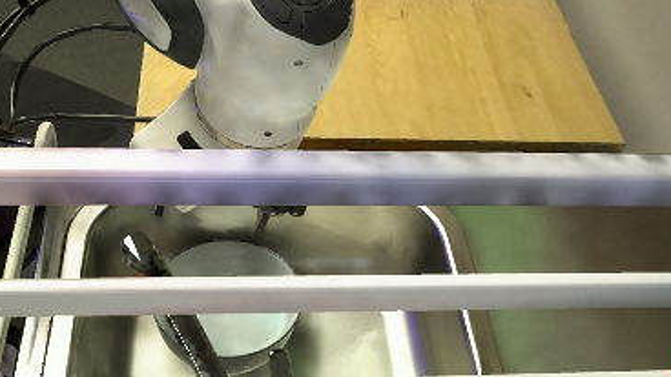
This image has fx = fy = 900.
Measured from the camera, the spot at pixel 166,115 is 0.63 metres away.
The vector from the spot at pixel 398,46 to the spot at pixel 533,101 has a length of 0.21 metres.
Between the spot at pixel 398,46 and the spot at pixel 143,8, the lens is nearest to the spot at pixel 143,8.
The depth of the spot at pixel 453,59 is 1.32 metres.
By my estimate, the spot at pixel 482,48 is 1.35 metres from the camera.
Along the camera's viewing axis, the spot at pixel 533,101 is 1.27 metres out.
The spot at pixel 174,363 lies at roughly 1.08 metres from the camera.
